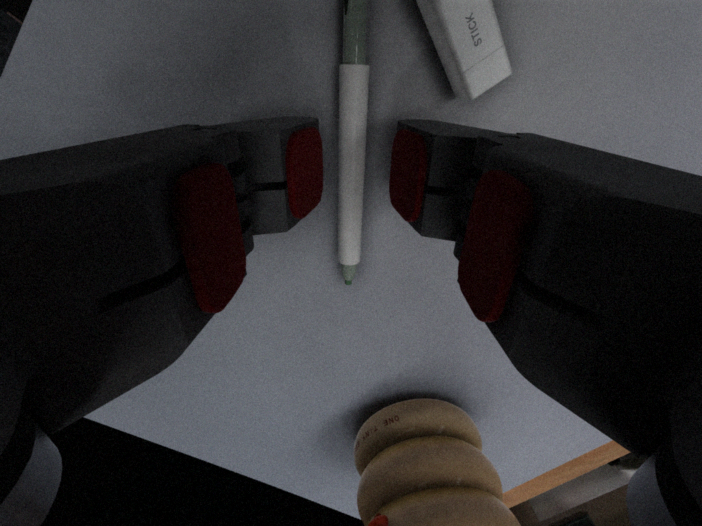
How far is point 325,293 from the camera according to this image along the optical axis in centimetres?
19.3

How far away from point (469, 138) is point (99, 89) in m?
0.152

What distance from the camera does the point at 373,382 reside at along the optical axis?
23.7 cm

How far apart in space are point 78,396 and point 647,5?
228 millimetres

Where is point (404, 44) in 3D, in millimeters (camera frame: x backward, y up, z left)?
(-132, 93, -23)

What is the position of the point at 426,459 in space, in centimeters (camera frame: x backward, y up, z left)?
(-19.9, -12.6, -4.8)

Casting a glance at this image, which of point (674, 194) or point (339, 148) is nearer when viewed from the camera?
point (674, 194)

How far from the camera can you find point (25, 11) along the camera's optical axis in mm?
392

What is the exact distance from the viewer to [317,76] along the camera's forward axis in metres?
0.136

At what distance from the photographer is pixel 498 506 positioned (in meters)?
0.184

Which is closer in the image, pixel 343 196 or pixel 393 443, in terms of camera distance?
pixel 343 196

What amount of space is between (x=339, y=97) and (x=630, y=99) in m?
0.140

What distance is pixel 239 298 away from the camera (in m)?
0.190

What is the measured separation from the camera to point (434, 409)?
0.752 ft

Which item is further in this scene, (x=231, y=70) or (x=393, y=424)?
(x=393, y=424)

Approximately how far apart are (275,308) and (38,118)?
0.141 meters

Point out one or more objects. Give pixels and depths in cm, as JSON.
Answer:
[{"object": "white glue stick", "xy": [456, 40], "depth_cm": 11.6}, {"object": "white marker pen", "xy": [355, 96], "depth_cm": 13.0}]

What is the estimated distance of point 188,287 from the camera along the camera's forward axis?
0.200ft
